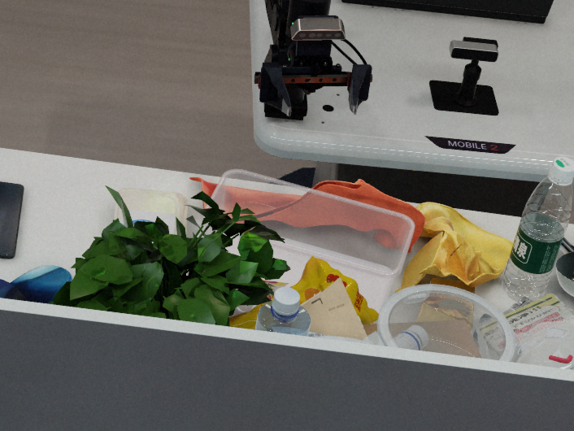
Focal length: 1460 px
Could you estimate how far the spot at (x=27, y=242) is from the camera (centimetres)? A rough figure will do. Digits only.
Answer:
199
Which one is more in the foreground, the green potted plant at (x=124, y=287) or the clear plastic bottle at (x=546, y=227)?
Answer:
green potted plant
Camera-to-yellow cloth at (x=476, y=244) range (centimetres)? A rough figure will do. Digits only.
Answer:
212
